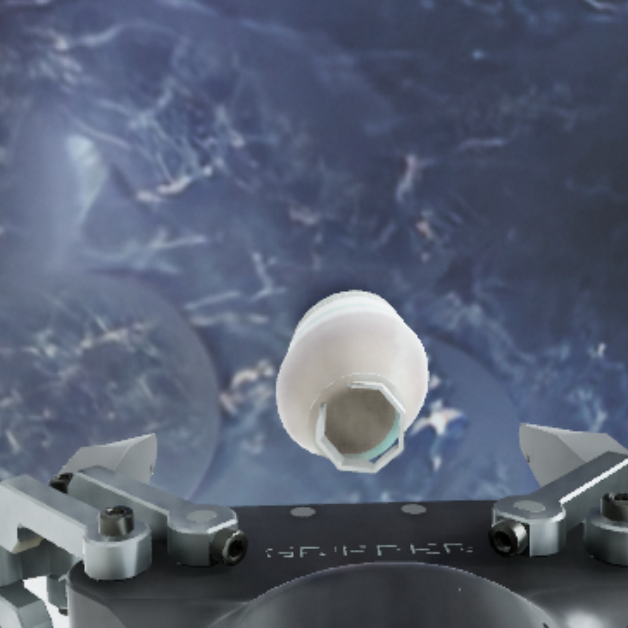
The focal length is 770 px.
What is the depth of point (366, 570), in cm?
8.9
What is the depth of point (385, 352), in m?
0.283
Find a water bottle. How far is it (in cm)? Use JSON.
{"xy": [345, 378], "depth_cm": 26.0}
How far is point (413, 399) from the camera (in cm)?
28.6
